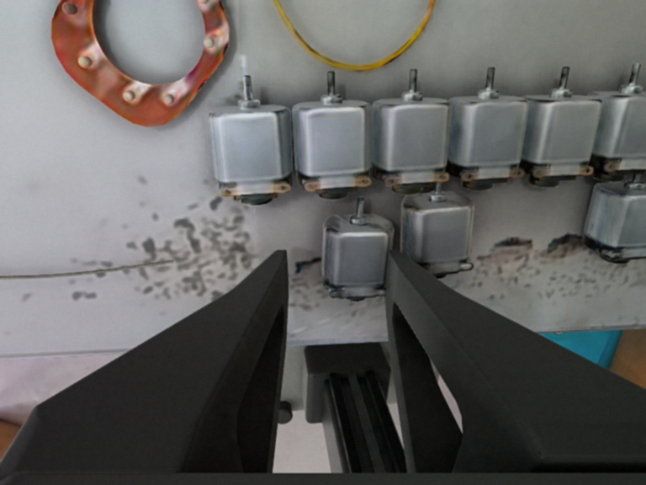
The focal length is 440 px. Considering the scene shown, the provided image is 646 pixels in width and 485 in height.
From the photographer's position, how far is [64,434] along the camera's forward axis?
0.043 m

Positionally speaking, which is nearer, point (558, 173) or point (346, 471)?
point (558, 173)

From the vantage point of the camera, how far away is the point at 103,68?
99mm

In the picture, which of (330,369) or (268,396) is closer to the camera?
(268,396)

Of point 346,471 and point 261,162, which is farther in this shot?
point 346,471

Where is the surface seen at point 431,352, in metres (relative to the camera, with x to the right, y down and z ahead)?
(0.019, 0.019, 0.076)

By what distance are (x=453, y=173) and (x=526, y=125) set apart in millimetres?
22

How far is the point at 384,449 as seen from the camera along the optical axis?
66.6cm

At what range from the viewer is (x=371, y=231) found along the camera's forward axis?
11.3 centimetres

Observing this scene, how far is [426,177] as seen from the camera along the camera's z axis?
0.351 ft

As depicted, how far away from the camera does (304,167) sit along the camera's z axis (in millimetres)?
104

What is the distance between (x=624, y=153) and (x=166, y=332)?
4.63 inches

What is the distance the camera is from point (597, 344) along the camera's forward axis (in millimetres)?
629

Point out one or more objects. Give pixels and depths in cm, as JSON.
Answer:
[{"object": "red ring", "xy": [71, 29], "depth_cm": 9.5}, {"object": "small motor", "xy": [356, 255], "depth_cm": 11.4}, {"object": "yellow rubber band", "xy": [336, 65], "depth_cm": 10.7}]

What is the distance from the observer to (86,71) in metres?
0.099

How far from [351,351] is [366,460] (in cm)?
23.3

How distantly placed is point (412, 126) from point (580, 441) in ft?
0.247

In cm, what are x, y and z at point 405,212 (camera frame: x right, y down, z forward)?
(2.2, -0.8, 11.7)
